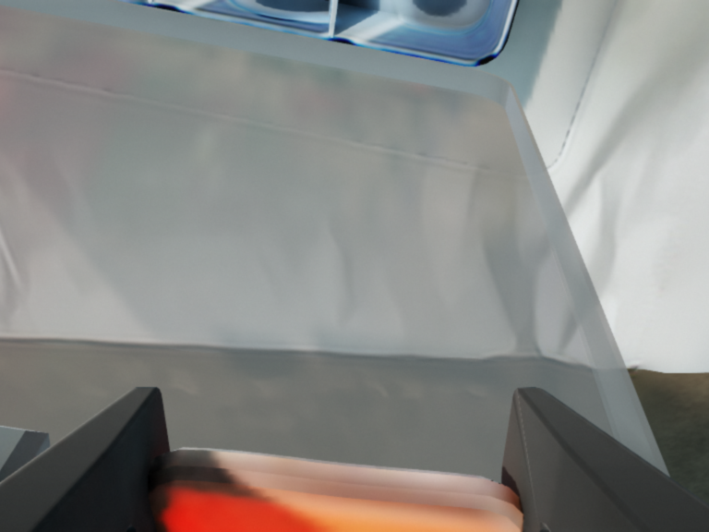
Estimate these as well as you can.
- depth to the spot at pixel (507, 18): 28 centimeters
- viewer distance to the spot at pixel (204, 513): 8 centimeters
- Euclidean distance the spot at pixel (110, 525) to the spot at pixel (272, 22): 26 centimeters
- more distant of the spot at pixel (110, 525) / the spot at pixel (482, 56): The spot at pixel (482, 56)
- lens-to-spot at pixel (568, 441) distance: 6 centimeters
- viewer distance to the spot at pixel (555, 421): 7 centimeters
